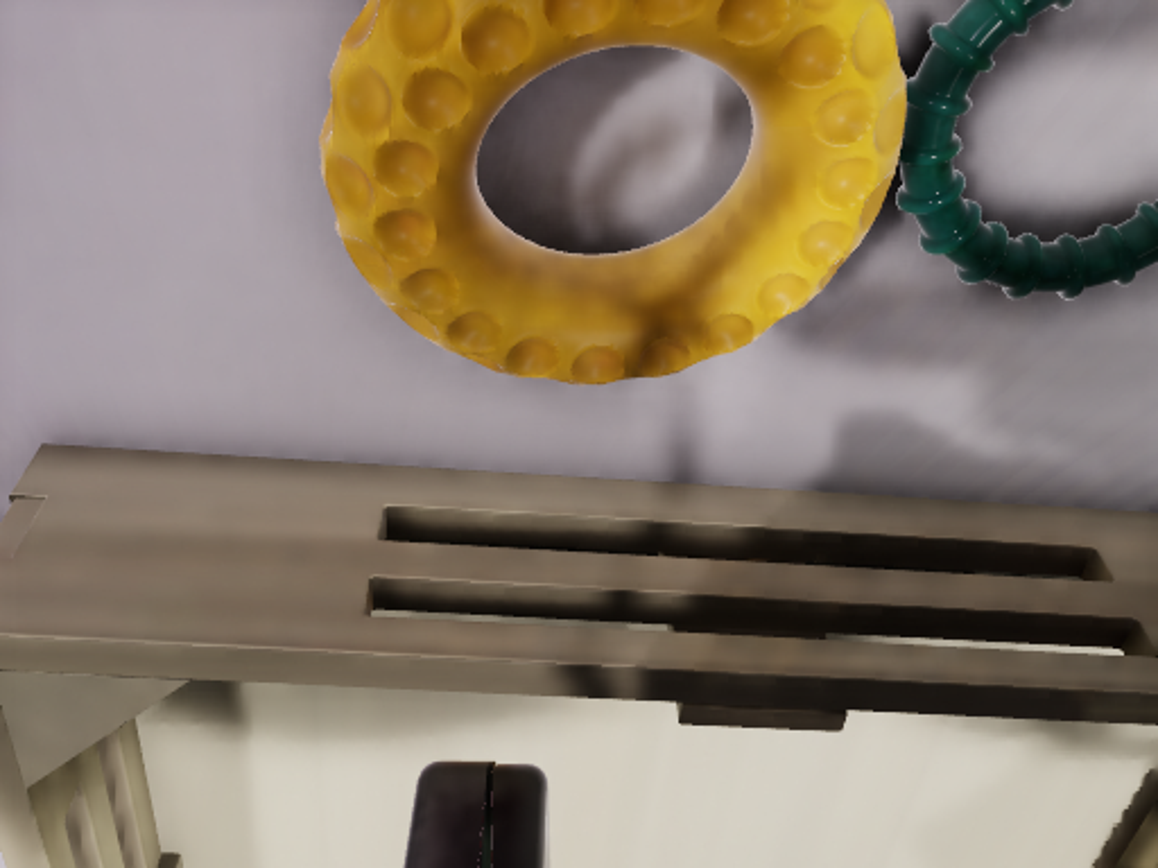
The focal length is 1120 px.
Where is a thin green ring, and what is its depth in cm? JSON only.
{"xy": [1025, 274], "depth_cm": 19.6}
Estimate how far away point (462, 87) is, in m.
0.15
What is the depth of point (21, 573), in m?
0.20
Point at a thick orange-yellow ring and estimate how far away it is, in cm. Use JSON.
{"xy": [494, 301], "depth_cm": 17.7}
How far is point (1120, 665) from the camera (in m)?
0.20
